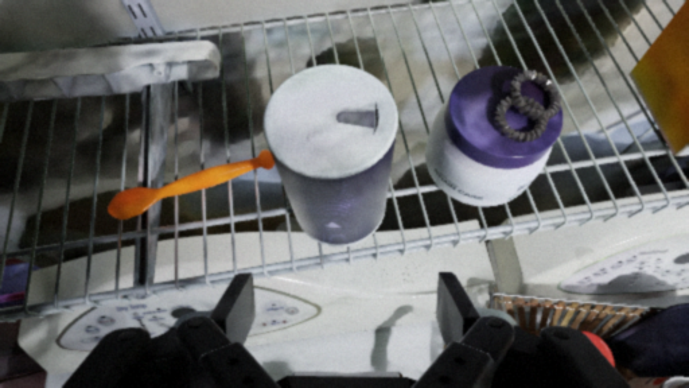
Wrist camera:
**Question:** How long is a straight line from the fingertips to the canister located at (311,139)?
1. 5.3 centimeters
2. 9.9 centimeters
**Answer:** 2

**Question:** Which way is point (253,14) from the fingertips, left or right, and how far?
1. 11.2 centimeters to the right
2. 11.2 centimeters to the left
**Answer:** 2

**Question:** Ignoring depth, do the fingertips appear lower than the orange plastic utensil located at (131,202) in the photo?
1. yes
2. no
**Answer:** 1

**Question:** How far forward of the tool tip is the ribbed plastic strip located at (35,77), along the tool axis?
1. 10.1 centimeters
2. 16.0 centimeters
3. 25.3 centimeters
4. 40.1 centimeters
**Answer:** 3

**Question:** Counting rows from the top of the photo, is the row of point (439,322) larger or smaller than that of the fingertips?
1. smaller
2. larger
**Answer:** 2

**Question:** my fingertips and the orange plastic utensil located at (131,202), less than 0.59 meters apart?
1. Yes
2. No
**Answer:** 1

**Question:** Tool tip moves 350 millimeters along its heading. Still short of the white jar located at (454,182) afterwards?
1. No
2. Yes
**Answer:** 1

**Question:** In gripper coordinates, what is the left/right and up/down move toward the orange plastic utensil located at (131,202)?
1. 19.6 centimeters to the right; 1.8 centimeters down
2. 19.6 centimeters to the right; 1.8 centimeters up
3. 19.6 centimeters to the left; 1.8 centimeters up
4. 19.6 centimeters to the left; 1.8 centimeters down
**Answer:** 4

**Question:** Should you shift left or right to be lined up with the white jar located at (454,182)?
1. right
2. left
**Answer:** 1

